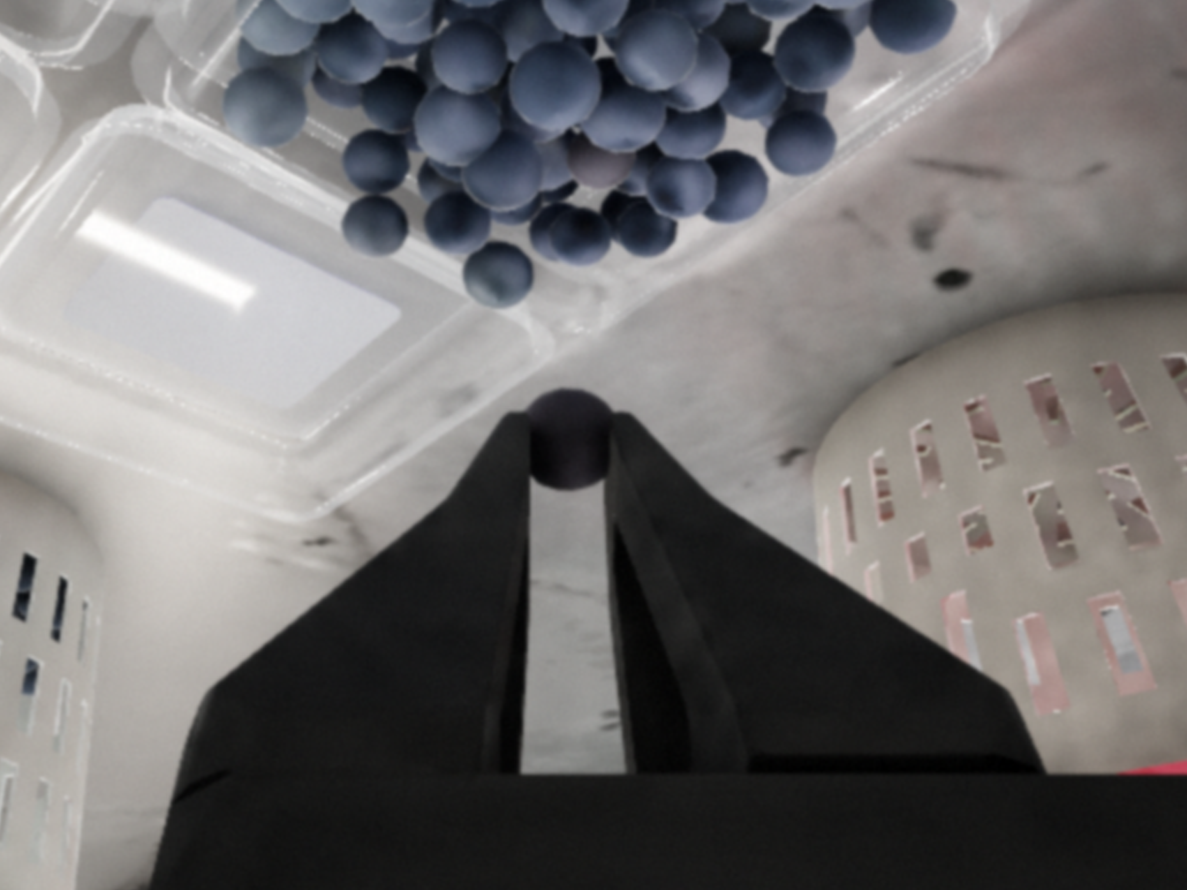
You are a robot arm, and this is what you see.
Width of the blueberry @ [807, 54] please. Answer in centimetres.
about 1.3 cm
